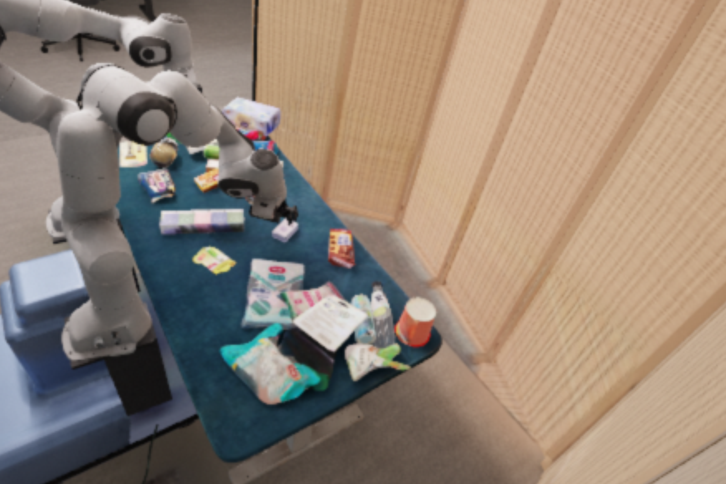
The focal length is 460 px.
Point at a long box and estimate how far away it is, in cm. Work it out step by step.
Position in the image: (227, 216)
Endpoints: (159, 222), (243, 220)
Size in pixels = sqrt((243 - 159)^2 + (222 - 220)^2) = 84 px
Actual size: about 27.8 cm
Distance from the camera = focal length * actual size / size in pixels = 460 * 27.8 / 84 = 152.2 cm
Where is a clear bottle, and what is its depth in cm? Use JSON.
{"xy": [383, 330], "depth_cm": 130.0}
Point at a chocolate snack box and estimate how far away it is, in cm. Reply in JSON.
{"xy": [338, 237], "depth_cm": 159.6}
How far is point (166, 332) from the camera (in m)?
1.292
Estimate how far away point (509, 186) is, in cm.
194.8
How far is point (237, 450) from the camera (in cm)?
108.2
